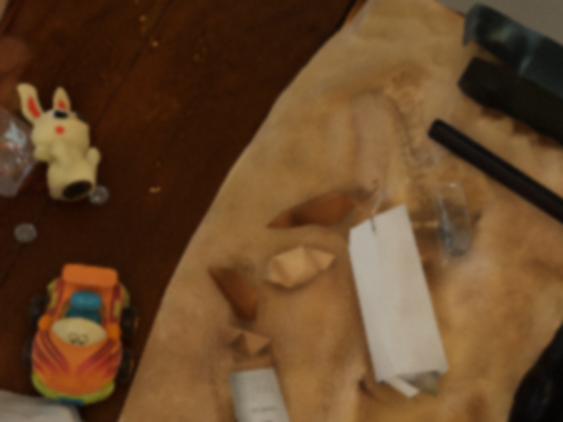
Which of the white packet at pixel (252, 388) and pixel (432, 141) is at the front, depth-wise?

white packet at pixel (252, 388)

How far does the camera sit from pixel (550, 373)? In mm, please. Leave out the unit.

837

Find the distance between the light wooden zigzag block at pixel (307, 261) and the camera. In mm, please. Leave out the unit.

904

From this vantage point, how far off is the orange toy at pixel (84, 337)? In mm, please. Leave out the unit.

781

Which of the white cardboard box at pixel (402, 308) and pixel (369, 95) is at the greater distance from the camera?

pixel (369, 95)

